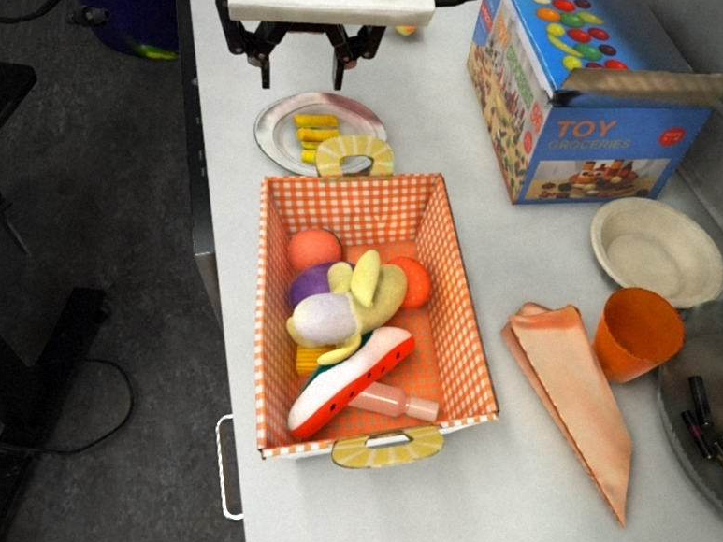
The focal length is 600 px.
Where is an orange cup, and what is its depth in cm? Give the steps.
Pixel: (627, 354)
Edges: (615, 291), (653, 367)
Apparent size = √((653 - 615)² + (367 - 291)²) = 85 px
Real size ≈ 7.8 cm
Distance = focal length · real size / apparent size = 600 · 7.8 / 85 = 55.1 cm
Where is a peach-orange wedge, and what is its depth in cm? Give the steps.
Pixel: (590, 406)
Edges: (557, 426), (611, 392)
Apparent size = √((611 - 557)² + (426 - 392)²) = 64 px
Real size ≈ 6.1 cm
Distance = focal length · real size / apparent size = 600 · 6.1 / 64 = 57.2 cm
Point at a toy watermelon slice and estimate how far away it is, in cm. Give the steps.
Pixel: (335, 379)
Edges: (288, 422), (400, 329)
Apparent size = √((400 - 288)² + (422 - 329)²) = 146 px
Real size ≈ 12.2 cm
Distance = focal length · real size / apparent size = 600 · 12.2 / 146 = 50.1 cm
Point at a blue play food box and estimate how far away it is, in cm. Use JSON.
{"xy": [614, 91], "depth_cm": 61.9}
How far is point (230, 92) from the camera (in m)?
0.80
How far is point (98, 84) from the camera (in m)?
2.00
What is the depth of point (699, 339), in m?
0.65
